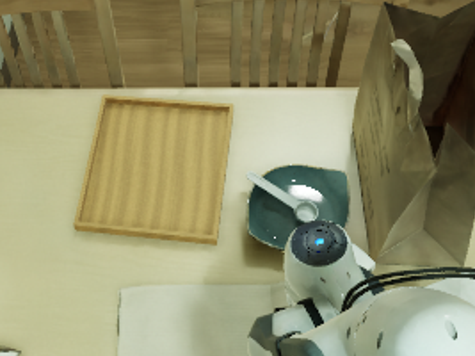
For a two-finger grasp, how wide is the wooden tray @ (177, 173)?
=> 0.25 m.
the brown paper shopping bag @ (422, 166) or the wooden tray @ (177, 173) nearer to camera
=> The brown paper shopping bag.
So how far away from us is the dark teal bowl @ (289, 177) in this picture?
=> 1.39 m.
